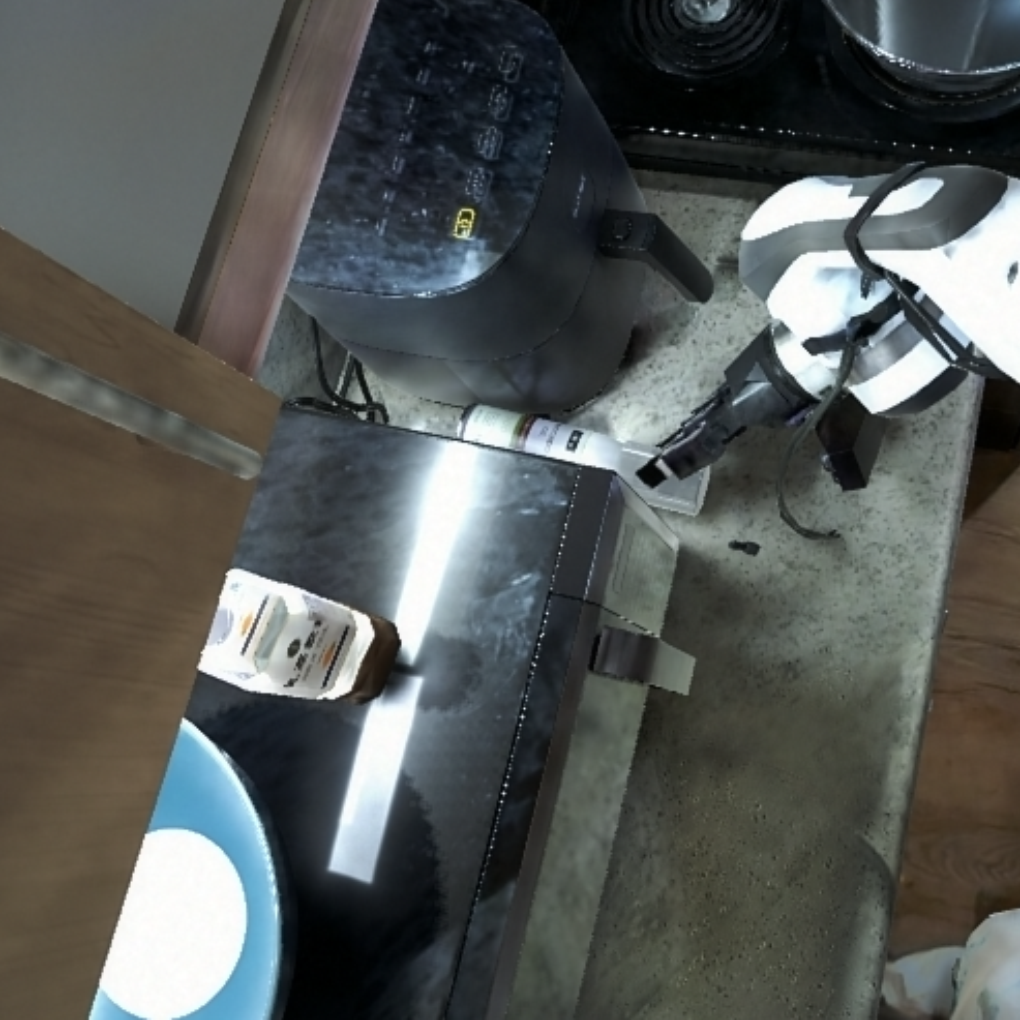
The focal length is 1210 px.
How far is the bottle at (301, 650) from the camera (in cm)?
68.1
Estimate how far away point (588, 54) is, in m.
1.178
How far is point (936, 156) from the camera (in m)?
1.054
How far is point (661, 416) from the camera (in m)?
1.118
